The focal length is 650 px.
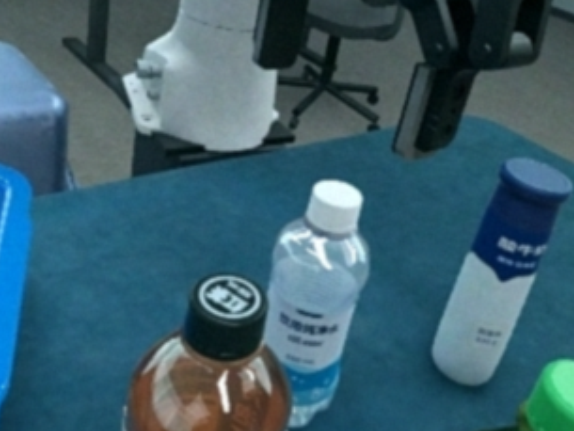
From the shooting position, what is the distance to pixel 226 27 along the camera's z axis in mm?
675

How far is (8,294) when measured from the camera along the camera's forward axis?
1.160ft

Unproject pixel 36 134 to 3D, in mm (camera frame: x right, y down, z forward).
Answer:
(-286, -96, 746)

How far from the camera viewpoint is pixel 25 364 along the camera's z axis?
17.74 inches

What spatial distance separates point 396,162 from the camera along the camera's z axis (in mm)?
806

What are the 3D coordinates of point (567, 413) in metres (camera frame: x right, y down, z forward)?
(0.091, 0.062, 0.217)

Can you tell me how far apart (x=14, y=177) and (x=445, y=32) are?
0.33 meters

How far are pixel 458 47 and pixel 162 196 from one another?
1.543ft

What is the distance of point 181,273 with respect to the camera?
555 millimetres

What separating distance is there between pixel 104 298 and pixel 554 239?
0.48 m

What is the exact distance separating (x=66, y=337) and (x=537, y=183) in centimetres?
34.0

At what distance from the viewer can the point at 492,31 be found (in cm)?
19.7

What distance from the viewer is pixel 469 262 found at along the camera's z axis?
47.0 cm

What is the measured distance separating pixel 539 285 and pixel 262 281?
0.28 meters

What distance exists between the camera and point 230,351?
238 mm

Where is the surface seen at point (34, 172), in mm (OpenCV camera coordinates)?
(-296, -55, 772)

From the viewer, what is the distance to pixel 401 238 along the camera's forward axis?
0.66 metres
